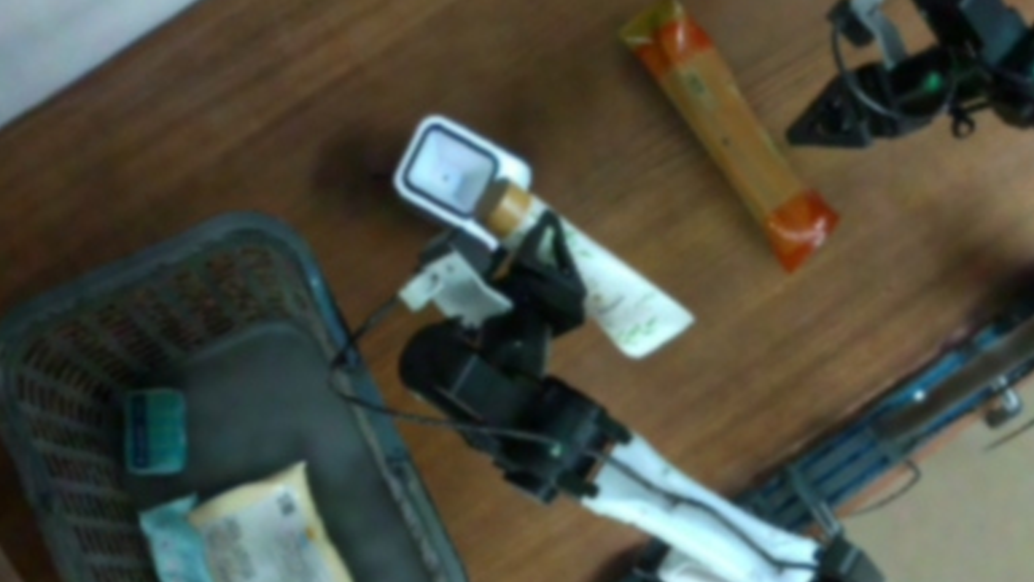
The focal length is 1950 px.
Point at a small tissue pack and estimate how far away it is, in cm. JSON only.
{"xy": [157, 421], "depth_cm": 186.7}
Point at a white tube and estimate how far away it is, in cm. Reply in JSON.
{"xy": [652, 319], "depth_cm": 167.2}
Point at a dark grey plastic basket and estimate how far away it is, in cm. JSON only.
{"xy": [370, 480], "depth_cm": 189.6}
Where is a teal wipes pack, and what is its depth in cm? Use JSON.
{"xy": [181, 542], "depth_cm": 182.4}
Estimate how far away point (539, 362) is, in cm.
154.5
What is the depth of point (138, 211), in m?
1.949
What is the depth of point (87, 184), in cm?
195.0
